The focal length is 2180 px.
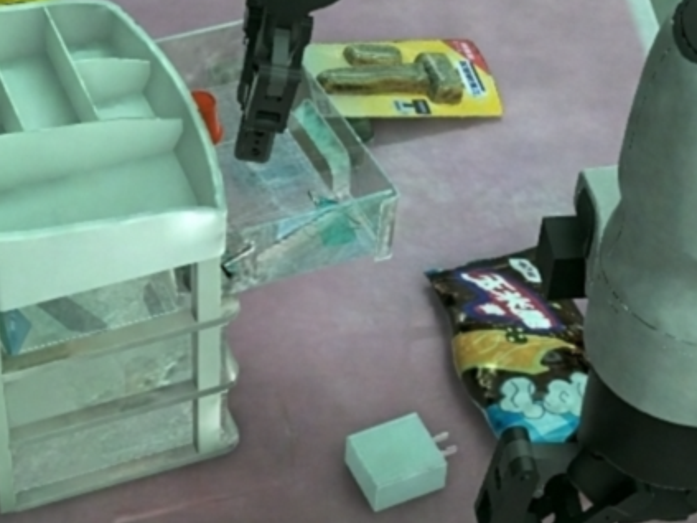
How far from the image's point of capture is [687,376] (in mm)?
824

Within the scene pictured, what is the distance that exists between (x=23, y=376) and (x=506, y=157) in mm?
490

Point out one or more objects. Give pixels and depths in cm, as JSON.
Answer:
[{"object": "white charger plug", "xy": [386, 472], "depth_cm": 138.7}]

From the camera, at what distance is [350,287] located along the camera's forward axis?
5.044 ft

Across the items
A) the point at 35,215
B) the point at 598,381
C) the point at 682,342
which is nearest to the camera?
the point at 682,342

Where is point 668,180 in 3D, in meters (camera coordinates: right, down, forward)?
(0.113, -0.029, 0.770)

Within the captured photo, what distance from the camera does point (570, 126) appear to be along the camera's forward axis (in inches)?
65.93

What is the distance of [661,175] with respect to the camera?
772mm

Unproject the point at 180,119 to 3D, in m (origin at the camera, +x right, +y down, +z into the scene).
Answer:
(-0.103, -0.087, 1.333)

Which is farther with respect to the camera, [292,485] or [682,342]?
[292,485]

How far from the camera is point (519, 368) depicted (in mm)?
1445

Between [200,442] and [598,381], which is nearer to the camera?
[598,381]

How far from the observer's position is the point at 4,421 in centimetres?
131.8

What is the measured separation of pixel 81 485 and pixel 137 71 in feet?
0.870

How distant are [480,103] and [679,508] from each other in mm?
780

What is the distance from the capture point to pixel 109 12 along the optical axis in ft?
4.609

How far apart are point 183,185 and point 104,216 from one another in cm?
5.4

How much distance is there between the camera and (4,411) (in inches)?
51.66
